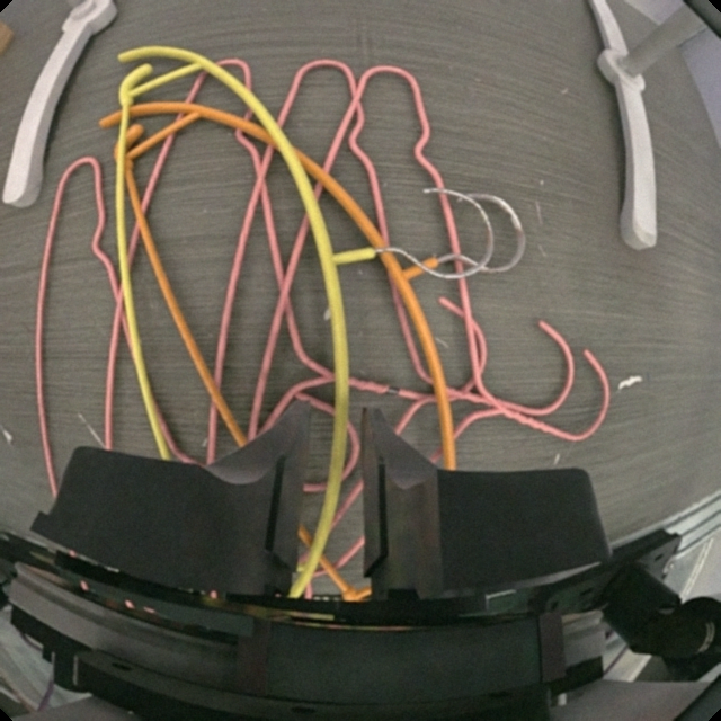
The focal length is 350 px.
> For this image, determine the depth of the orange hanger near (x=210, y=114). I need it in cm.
15.1
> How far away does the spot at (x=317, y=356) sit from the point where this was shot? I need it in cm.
18.8
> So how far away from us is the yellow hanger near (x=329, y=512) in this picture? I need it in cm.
16.0
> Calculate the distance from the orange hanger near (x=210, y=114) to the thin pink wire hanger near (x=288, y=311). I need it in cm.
13.0
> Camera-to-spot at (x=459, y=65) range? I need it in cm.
18.0
